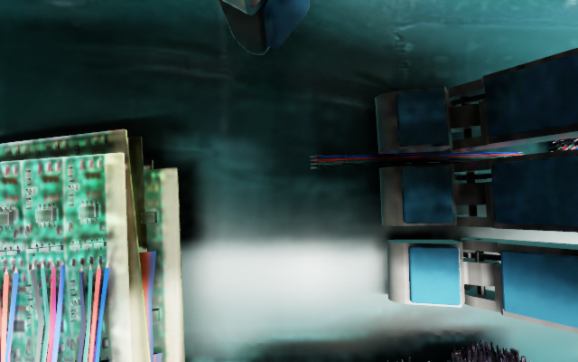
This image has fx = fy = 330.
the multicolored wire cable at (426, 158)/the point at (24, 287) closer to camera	point at (24, 287)
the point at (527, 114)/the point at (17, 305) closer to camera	point at (17, 305)
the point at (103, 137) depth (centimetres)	10
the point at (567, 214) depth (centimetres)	10
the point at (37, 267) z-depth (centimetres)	9
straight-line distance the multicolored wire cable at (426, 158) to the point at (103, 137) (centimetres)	13
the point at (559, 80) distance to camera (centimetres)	11
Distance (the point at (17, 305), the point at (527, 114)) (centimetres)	17
